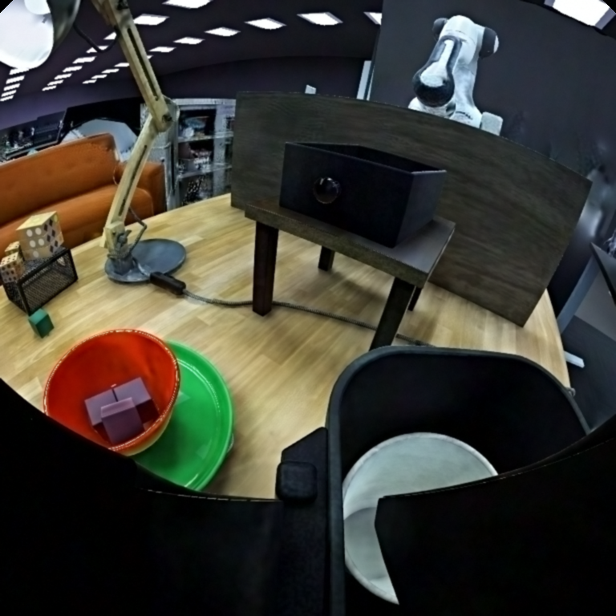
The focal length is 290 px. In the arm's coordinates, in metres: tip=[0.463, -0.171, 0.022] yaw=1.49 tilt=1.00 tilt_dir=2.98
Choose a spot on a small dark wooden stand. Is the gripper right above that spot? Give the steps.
Small dark wooden stand: pixel (435, 237)
Spot straight below the gripper: (327, 517)
Error right in the picture ≈ 0.133 m
Error up in the picture ≈ 0.258 m
Picture right, in the arm's axes = (cos(yaw), sin(yaw)) = (cos(1.49), sin(1.49)) = (0.081, 0.997)
Picture up, in the arm's axes = (-sin(yaw), cos(yaw)) = (-0.997, 0.081)
Move = error right × picture right + error up × picture up = 0.133 × (0.081, 0.997) + 0.258 × (-0.997, 0.081) = (-0.246, 0.153) m
New position = tip + move = (0.463, -0.171) + (-0.246, 0.153) = (0.217, -0.018) m
Distance to move = √((-0.246)² + 0.153²) = 0.290 m
Lined up (within 0.02 m)? 0.290 ≥ 0.02, so no
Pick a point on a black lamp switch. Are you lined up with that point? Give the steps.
Black lamp switch: pixel (170, 285)
Spot straight below the gripper: (327, 517)
Error right in the picture ≈ -0.181 m
Error up in the picture ≈ 0.298 m
Picture right, in the arm's axes = (cos(yaw), sin(yaw)) = (cos(1.49), sin(1.49)) = (0.081, 0.997)
Picture up, in the arm's axes = (-sin(yaw), cos(yaw)) = (-0.997, 0.081)
Move = error right × picture right + error up × picture up = -0.181 × (0.081, 0.997) + 0.298 × (-0.997, 0.081) = (-0.312, -0.156) m
New position = tip + move = (0.463, -0.171) + (-0.312, -0.156) = (0.151, -0.327) m
Distance to move = √((-0.312)² + (-0.156)²) = 0.349 m
Lined up (within 0.02 m)? 0.349 ≥ 0.02, so no
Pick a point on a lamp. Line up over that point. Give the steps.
Lamp: pixel (138, 265)
Spot straight below the gripper: (327, 517)
Error right in the picture ≈ -0.252 m
Error up in the picture ≈ 0.335 m
Picture right, in the arm's axes = (cos(yaw), sin(yaw)) = (cos(1.49), sin(1.49)) = (0.081, 0.997)
Picture up, in the arm's axes = (-sin(yaw), cos(yaw)) = (-0.997, 0.081)
Move = error right × picture right + error up × picture up = -0.252 × (0.081, 0.997) + 0.335 × (-0.997, 0.081) = (-0.354, -0.224) m
New position = tip + move = (0.463, -0.171) + (-0.354, -0.224) = (0.109, -0.395) m
Distance to move = √((-0.354)² + (-0.224)²) = 0.419 m
Lined up already (within 0.02 m)? 0.419 ≥ 0.02, so no
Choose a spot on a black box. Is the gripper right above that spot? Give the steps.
Black box: pixel (338, 189)
Spot straight below the gripper: (327, 517)
Error right in the picture ≈ 0.016 m
Error up in the picture ≈ 0.230 m
Picture right, in the arm's axes = (cos(yaw), sin(yaw)) = (cos(1.49), sin(1.49)) = (0.081, 0.997)
Picture up, in the arm's axes = (-sin(yaw), cos(yaw)) = (-0.997, 0.081)
Move = error right × picture right + error up × picture up = 0.016 × (0.081, 0.997) + 0.230 × (-0.997, 0.081) = (-0.228, 0.035) m
New position = tip + move = (0.463, -0.171) + (-0.228, 0.035) = (0.235, -0.136) m
Distance to move = √((-0.228)² + 0.035²) = 0.231 m
Lined up (within 0.02 m)? 0.231 ≥ 0.02, so no
